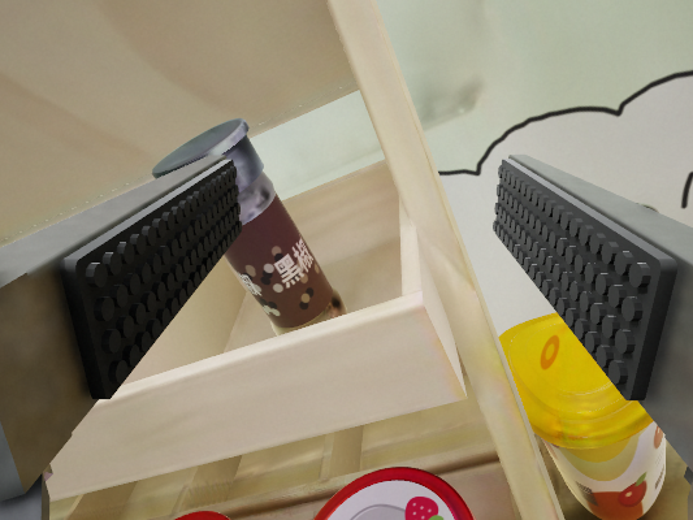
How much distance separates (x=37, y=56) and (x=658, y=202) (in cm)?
40.7

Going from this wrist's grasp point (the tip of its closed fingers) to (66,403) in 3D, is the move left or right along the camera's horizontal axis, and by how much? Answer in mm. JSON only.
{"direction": "left", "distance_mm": 40}

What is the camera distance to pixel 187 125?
259 millimetres

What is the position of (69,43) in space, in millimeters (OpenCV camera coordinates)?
(-115, -90, 206)

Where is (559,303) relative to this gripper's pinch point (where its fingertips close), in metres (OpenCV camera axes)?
(0.031, 0.026, -0.051)

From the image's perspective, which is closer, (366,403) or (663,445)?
(366,403)

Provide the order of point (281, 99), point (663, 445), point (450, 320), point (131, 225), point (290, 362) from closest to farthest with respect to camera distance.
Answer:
point (131, 225) < point (290, 362) < point (450, 320) < point (281, 99) < point (663, 445)

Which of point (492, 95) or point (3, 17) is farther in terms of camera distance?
point (492, 95)

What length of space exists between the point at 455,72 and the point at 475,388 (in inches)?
8.61

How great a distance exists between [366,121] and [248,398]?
0.762 feet

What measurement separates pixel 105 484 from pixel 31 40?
196 mm

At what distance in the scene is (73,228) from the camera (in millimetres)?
68

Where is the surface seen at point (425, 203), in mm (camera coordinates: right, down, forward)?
(32, -23, 192)

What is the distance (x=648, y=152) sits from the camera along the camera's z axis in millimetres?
349

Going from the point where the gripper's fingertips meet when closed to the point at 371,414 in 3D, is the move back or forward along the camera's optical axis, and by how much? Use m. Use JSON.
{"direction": "forward", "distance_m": 0.053}

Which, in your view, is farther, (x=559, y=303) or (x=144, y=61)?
(x=144, y=61)

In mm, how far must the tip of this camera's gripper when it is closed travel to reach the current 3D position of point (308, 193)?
148

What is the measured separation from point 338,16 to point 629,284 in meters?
0.158

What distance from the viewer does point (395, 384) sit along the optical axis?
0.581ft

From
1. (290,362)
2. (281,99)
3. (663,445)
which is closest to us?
(290,362)

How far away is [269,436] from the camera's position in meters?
0.199

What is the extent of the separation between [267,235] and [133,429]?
9.7 cm

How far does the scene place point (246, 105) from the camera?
0.254 meters

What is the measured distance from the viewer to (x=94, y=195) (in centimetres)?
29.8

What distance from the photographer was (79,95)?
0.230 m

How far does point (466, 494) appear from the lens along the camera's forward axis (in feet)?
0.994

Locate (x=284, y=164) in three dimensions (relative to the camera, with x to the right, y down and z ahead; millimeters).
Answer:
(-49, -75, 383)
